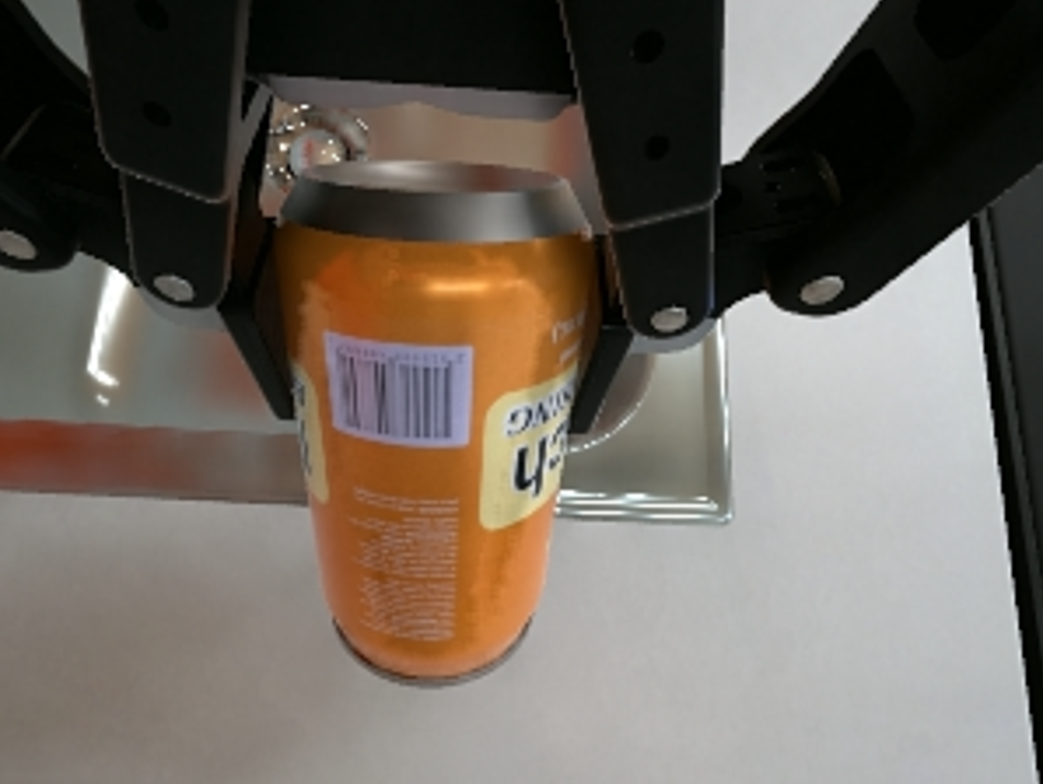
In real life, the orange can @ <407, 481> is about 0.112 m long.
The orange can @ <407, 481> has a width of 0.049 m.
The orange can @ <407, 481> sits 0.090 m from the camera.
